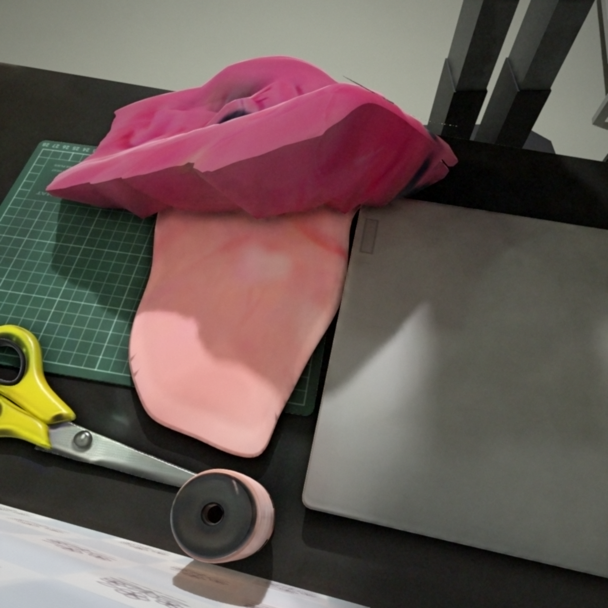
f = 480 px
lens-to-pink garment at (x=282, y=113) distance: 0.277 m.
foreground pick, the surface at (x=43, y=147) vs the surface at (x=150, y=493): The surface at (x=150, y=493).
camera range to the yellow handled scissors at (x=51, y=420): 0.313 m.
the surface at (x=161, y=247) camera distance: 0.373 m.
